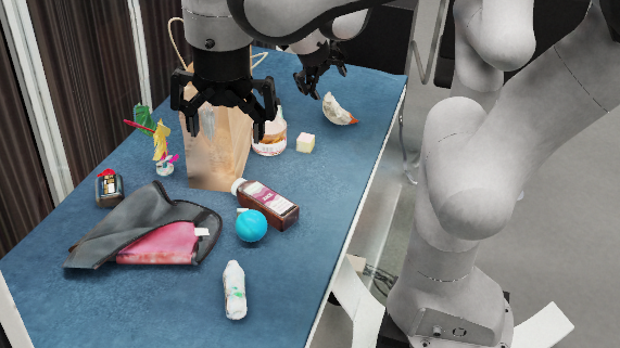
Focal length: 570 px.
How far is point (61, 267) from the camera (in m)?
1.025
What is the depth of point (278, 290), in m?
1.051
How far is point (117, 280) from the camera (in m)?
1.043
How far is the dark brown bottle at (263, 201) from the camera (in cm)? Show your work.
Real span ~ 14.5 cm
Edges: (238, 185), (295, 222)
Apparent span = sqrt((295 - 238)**2 + (222 - 185)**2) = 68 px
Distance from the camera = focal length * real span / apparent span = 570 * 14.5 / 68 = 121.5 cm
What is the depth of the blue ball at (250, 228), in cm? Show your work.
Real span ~ 6.2 cm
Edges: (250, 209), (250, 241)
Apparent span = 241 - 209 = 32 px
Distance from the camera = focal length * real span / apparent span = 570 * 6.2 / 32 = 110.4 cm
